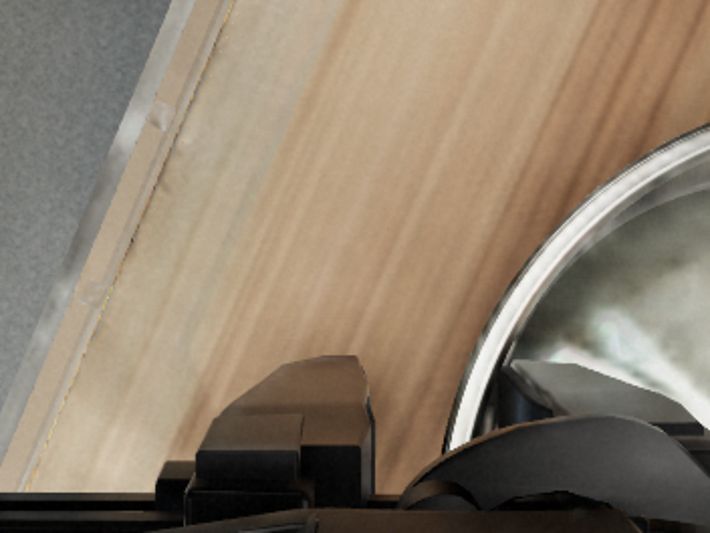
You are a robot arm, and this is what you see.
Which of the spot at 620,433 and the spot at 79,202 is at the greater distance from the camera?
The spot at 79,202.
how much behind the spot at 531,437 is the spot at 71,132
About 0.572 m.
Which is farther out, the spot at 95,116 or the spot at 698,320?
The spot at 95,116.
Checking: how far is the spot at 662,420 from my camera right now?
About 0.111 m.
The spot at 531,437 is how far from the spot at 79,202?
About 0.605 m.
